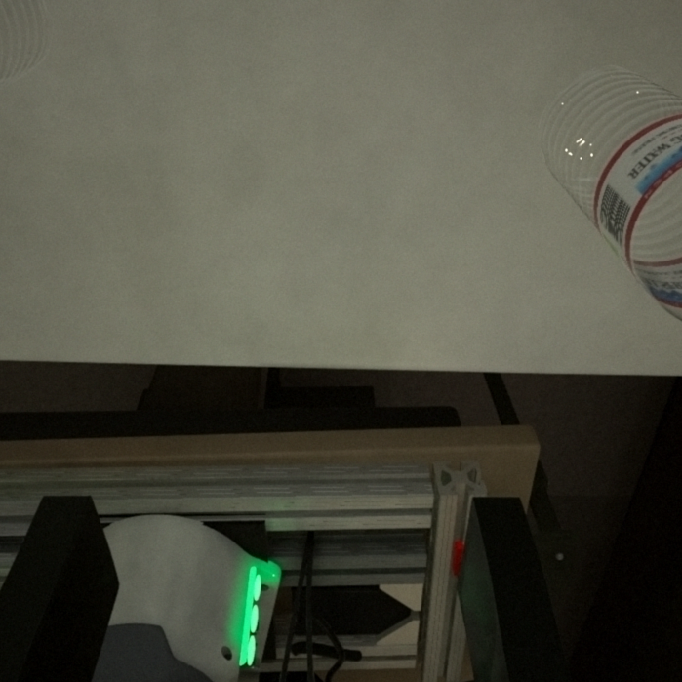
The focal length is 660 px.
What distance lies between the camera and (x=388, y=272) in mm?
397

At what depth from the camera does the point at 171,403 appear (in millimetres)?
625

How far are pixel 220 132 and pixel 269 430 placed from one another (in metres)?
0.292

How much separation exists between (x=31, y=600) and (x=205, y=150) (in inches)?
12.14

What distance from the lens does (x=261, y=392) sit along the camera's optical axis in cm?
67.2

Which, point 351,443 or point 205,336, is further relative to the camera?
point 351,443

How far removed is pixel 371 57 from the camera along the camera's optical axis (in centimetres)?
33.0

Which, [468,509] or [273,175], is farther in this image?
[468,509]

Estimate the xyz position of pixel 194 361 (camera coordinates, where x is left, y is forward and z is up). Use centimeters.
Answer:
(9.6, 43.1, -1.3)

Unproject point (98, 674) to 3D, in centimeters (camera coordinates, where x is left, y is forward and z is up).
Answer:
(15.4, 41.7, -21.1)

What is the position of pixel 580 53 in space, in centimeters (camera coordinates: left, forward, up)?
(-12.0, 33.0, 14.4)

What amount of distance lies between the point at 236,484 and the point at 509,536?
0.465 metres

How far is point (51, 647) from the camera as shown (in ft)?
0.262

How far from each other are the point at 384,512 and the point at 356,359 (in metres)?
0.160

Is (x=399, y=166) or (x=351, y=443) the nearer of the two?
(x=399, y=166)

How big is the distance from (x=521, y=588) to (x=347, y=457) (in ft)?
1.506

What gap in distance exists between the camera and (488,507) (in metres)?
0.092

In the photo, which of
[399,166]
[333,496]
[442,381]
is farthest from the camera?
[442,381]

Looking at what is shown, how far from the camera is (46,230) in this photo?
0.379 metres

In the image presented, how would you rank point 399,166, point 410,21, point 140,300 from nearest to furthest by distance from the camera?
point 410,21
point 399,166
point 140,300

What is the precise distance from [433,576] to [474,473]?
0.330ft

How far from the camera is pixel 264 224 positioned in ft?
1.243

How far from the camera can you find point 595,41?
0.327 m
